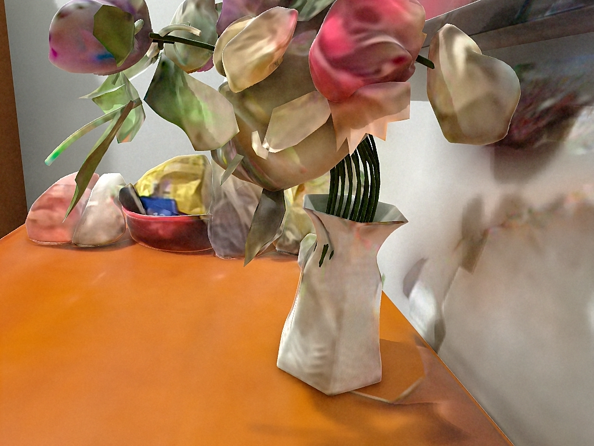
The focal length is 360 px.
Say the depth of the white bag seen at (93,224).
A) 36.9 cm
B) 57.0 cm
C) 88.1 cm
B) 57.0 cm
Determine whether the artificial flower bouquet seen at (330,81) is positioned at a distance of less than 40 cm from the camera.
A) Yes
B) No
A) Yes
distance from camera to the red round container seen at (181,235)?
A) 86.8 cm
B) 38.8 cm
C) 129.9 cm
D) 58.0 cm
D) 58.0 cm
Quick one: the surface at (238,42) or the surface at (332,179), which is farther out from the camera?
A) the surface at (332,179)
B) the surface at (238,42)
A) the surface at (332,179)
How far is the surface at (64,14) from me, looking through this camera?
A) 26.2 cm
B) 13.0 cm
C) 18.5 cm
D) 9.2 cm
C) 18.5 cm
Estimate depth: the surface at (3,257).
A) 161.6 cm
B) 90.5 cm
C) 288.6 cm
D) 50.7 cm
D) 50.7 cm
